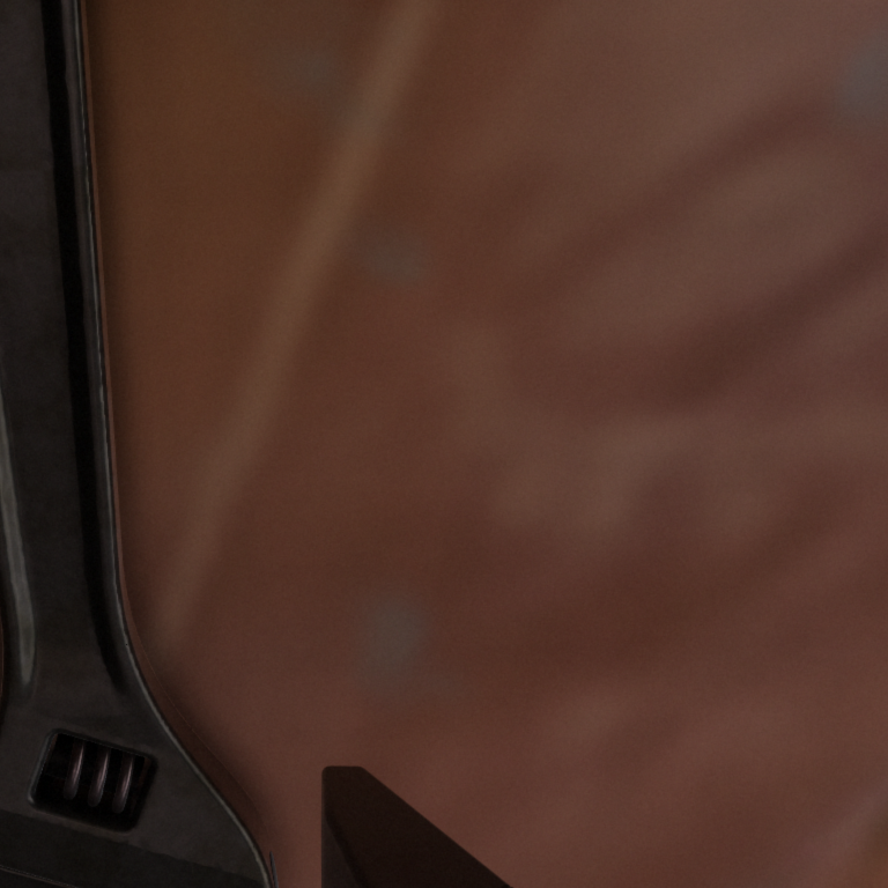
In the image from the wrist camera, what shift lines the gripper up on the surface at (20, 525)?
Left: 2.0 cm and up: 0.5 cm
Which side of the fingers is the dark adjustable wrench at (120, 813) on, and how far over?
Left: 0.9 cm
Please identify which of the surface at (20, 672) and the surface at (87, 80) is closest to the gripper fingertips.
The surface at (20, 672)
In the direction the fingers point, how far is the dark adjustable wrench ahead of the jaws?
Approximately 5.2 cm
Determine the vertical component, in the gripper camera image, of the dark adjustable wrench's offset from the gripper's pointing line.
Down: 4.0 cm
How far away along the pointing direction is the surface at (20, 525) from the gripper fingertips?
Approximately 5.2 cm
